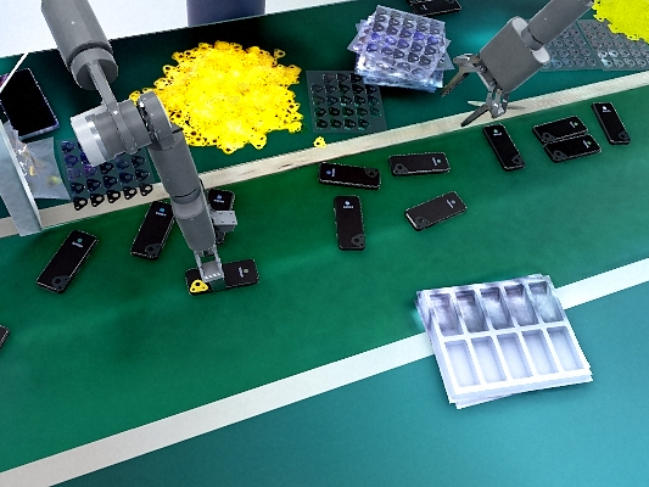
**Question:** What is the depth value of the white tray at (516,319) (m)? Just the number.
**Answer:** 1.077

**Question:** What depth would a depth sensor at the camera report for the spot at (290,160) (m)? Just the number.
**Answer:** 1.229

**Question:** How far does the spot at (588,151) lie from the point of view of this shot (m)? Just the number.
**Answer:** 1.321

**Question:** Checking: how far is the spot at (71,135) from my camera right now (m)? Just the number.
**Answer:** 1.202

